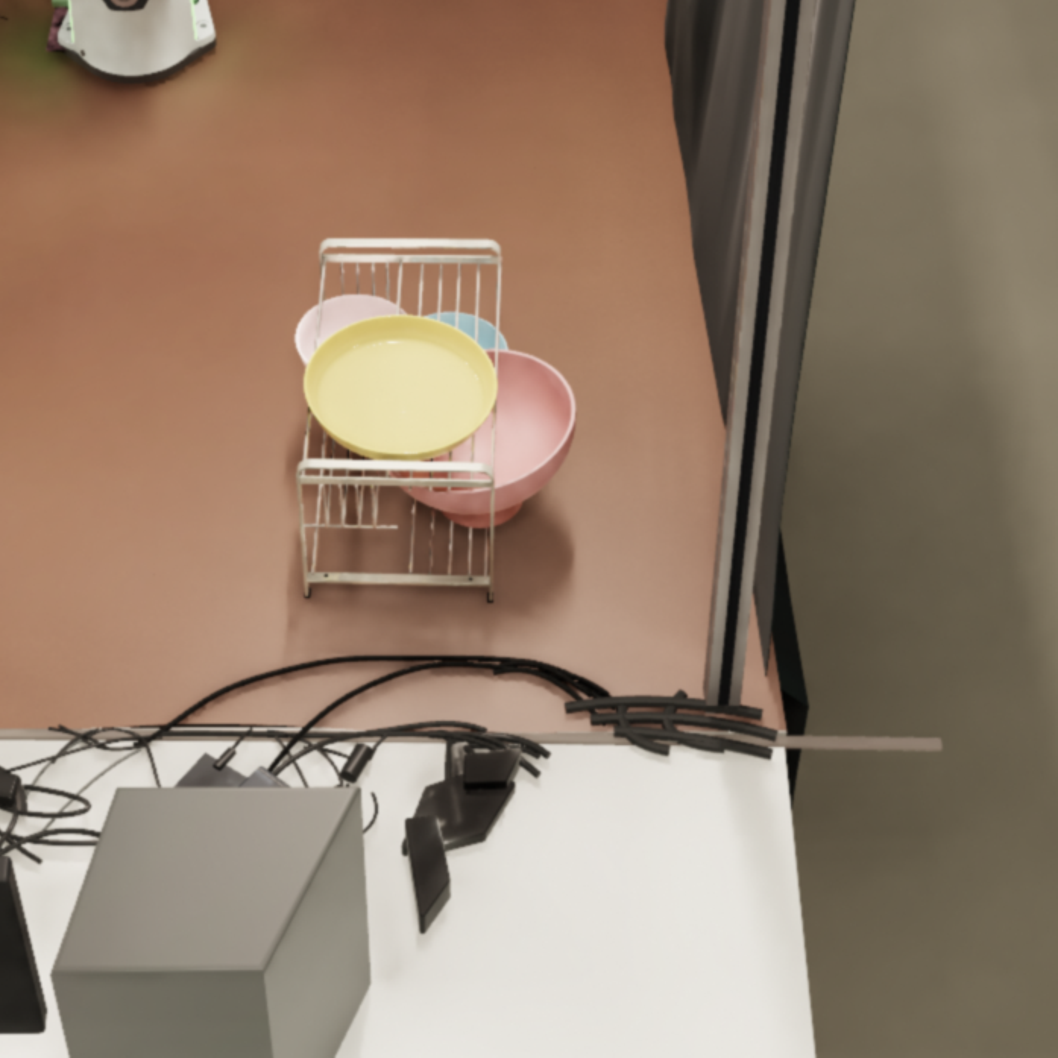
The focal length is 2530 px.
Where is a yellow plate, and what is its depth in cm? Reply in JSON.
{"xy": [389, 410], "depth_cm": 239.8}
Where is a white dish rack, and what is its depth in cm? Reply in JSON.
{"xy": [409, 579], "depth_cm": 244.5}
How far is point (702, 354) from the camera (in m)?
2.682
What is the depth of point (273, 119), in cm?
295.3
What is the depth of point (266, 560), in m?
2.503
